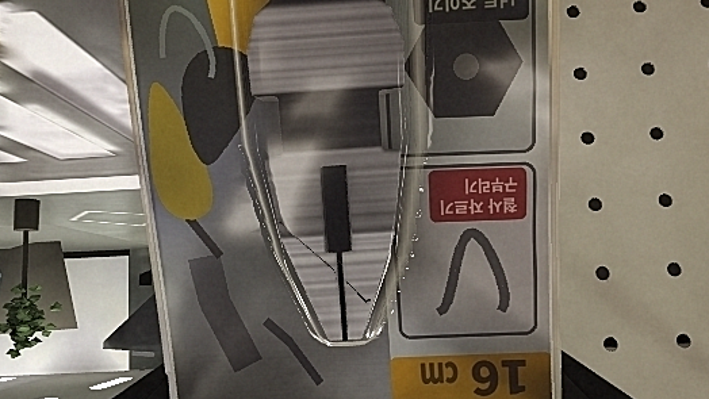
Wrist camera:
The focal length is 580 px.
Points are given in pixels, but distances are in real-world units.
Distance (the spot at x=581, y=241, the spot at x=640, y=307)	3.5 cm
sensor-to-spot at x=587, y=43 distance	25.5 cm
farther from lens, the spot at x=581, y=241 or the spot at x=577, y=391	the spot at x=581, y=241
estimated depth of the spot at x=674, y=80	25.0 cm
